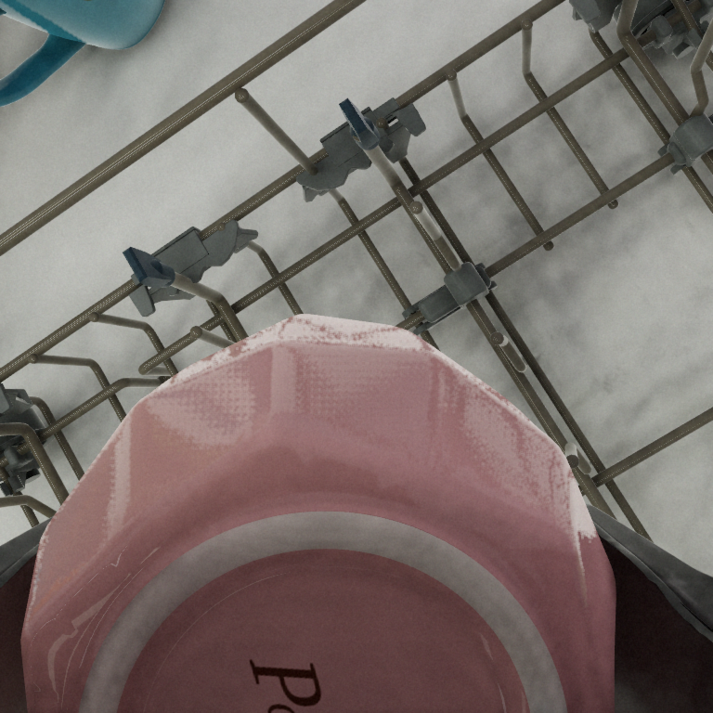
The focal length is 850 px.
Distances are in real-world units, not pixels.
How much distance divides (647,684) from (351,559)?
51 millimetres

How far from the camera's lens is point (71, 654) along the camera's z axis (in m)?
0.082

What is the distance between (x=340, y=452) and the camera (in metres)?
0.083

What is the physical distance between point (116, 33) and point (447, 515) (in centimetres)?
36.0

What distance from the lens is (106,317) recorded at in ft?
1.055

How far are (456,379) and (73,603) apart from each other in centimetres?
5.3

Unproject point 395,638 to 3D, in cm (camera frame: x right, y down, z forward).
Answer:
(0.4, 2.7, 8.3)

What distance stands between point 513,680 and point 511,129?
0.278m

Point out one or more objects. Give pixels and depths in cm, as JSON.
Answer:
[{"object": "wire dish rack", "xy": [225, 237], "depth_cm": 30.6}]

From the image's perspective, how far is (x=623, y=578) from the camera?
0.116 m

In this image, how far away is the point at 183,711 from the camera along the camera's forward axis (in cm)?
8.3

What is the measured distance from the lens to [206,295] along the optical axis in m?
0.325

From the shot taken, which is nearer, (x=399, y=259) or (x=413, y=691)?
(x=413, y=691)

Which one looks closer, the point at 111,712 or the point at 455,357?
the point at 111,712

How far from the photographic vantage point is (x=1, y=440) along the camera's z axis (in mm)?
373

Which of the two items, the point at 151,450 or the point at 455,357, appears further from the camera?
the point at 455,357

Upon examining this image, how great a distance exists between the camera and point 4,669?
107mm

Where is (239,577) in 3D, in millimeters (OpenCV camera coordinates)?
(-11, 21, 82)
